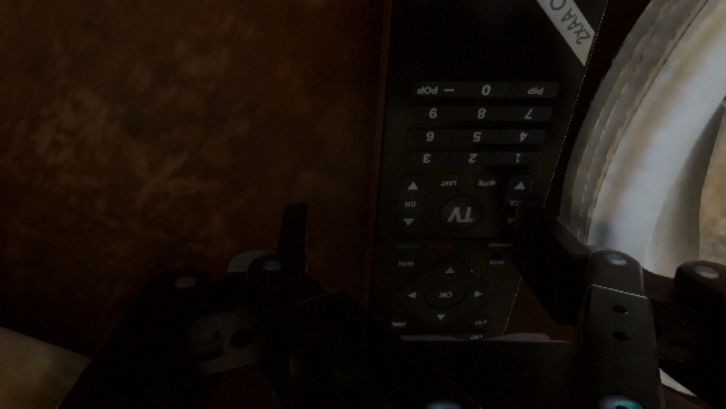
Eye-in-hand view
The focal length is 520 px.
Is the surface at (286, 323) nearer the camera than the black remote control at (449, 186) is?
Yes
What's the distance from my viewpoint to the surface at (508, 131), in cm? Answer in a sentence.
The distance from the camera to the surface at (508, 131) comes out to 15.0 cm.
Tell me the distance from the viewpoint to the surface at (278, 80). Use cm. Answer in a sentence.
In this image, the depth of the surface at (278, 80) is roughly 16.4 cm.
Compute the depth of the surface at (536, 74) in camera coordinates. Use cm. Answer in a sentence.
The distance from the camera to the surface at (536, 74) comes out to 14.0 cm.
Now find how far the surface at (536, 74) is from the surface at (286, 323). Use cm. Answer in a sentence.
The distance separating the surface at (286, 323) and the surface at (536, 74) is roughly 9.3 cm.
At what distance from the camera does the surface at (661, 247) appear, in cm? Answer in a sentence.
Seen from the camera, the surface at (661, 247) lies at a depth of 18.6 cm.
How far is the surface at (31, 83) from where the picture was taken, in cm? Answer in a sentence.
Seen from the camera, the surface at (31, 83) lies at a depth of 15.8 cm.
